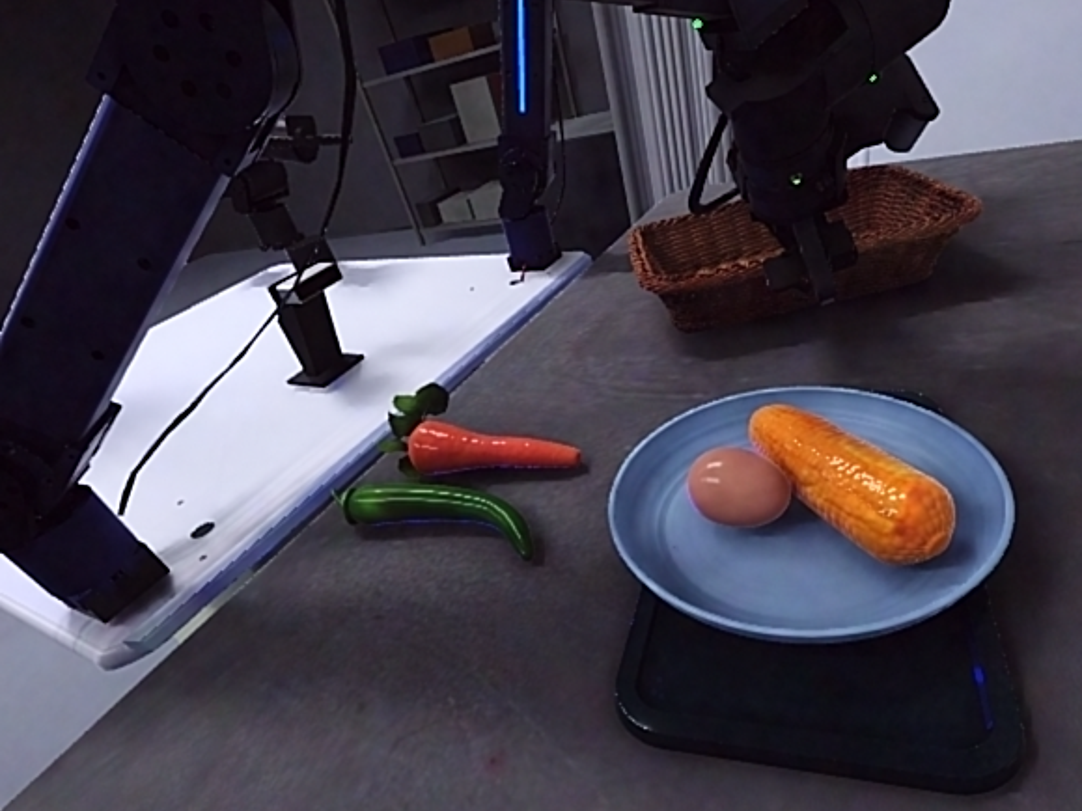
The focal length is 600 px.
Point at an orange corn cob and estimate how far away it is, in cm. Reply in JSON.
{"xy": [862, 500], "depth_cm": 27.9}
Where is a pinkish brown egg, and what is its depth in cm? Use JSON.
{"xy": [739, 480], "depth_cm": 30.8}
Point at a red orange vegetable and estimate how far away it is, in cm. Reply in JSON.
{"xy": [463, 448], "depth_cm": 44.0}
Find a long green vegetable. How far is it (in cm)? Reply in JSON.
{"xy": [443, 500], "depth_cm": 40.3}
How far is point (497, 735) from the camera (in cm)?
28.2
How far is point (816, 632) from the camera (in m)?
0.245
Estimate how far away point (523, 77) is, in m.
0.660
